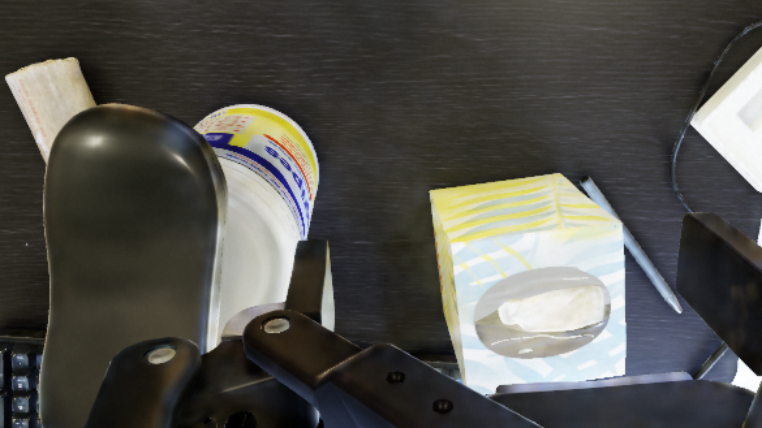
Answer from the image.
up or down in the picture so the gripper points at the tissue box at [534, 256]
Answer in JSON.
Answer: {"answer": "down"}
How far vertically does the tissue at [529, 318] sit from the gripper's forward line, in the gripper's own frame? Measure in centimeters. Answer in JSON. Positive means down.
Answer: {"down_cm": 15.3}
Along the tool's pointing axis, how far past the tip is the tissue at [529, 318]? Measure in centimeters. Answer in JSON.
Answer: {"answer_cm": 21.3}
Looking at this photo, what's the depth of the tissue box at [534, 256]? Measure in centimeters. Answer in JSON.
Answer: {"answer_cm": 41.3}
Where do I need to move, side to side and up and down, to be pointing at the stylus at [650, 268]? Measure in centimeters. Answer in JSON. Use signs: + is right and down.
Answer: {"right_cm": 21.2, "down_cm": 17.9}
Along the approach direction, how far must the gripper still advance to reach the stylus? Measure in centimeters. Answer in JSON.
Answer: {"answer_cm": 33.2}
